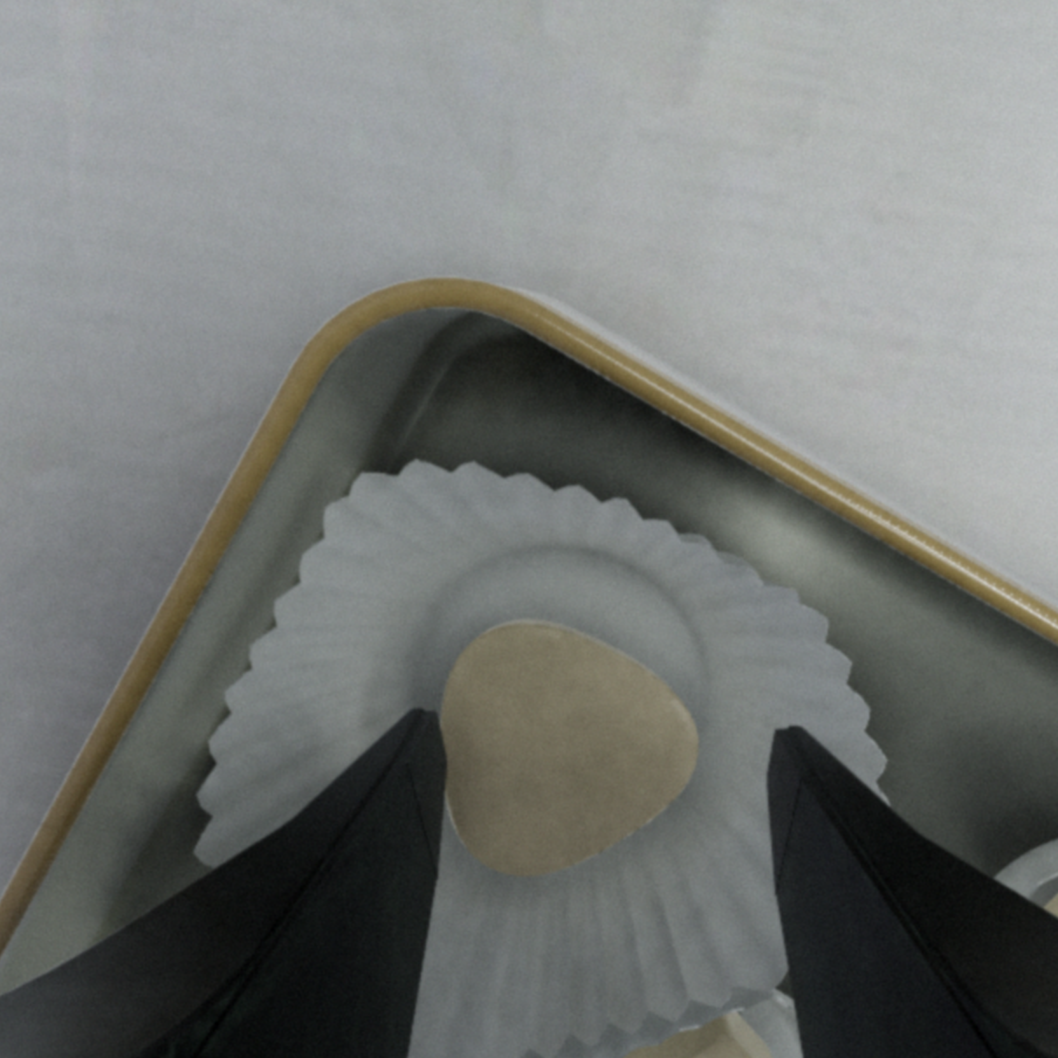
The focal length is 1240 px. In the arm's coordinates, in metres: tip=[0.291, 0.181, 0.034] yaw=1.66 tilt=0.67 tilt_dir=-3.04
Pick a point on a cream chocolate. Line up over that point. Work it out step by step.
Cream chocolate: at (596, 753)
Spot straight below the gripper: (600, 662)
Offset right in the image: about -0.001 m
Offset up in the image: about -0.011 m
Image right, in the arm's axes = (cos(yaw), sin(yaw)) = (cos(1.66), sin(1.66)) = (-0.089, 0.996)
Image up, in the arm's axes = (-sin(yaw), cos(yaw)) = (-0.996, -0.089)
Move = offset right * image right + offset up * image up = -0.001 * (-0.089, 0.996) + (-0.011) * (-0.996, -0.089) = (0.011, 0.000) m
New position = tip + move = (0.291, 0.181) + (0.011, 0.000) = (0.302, 0.181) m
Length of the move = sqrt(0.011^2 + 0.000^2) = 0.011 m
Lined up to begin with (within 0.02 m)? 0.011 < 0.02, so yes
